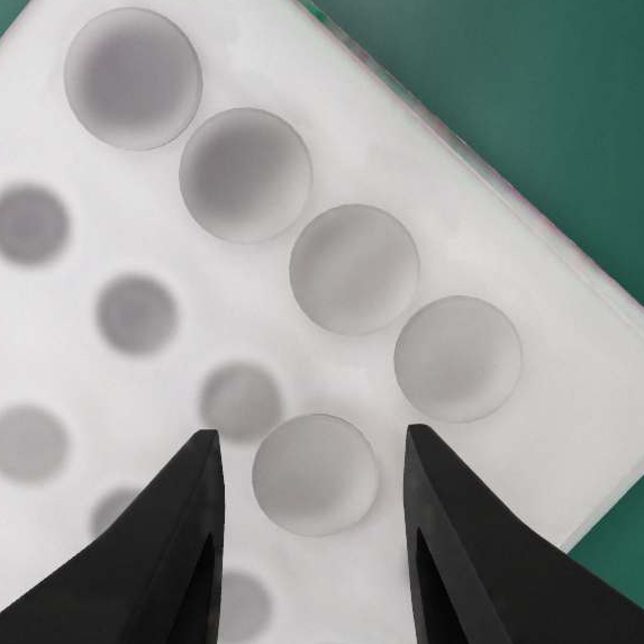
Length of the straight line joining the point at column 375, row 568 and the round grey disc at column 292, row 466? [millimeters]
23 millimeters

Determine the distance from the point at column 207, row 9 to the point at column 329, row 600. [millimeters]
93 millimeters

does the point at column 207, row 9 exceed 200 millimeters in distance from the camera
(yes/no)
no

From where the camera stands, is the point at column 8, row 373 or the point at column 177, row 518 closer?
the point at column 177, row 518

Where along the depth axis is the round grey disc at column 292, row 466, counting from the camera? [millimeters]
124 millimeters

distance from camera to the point at column 422, row 313? [millimeters]
122 millimeters

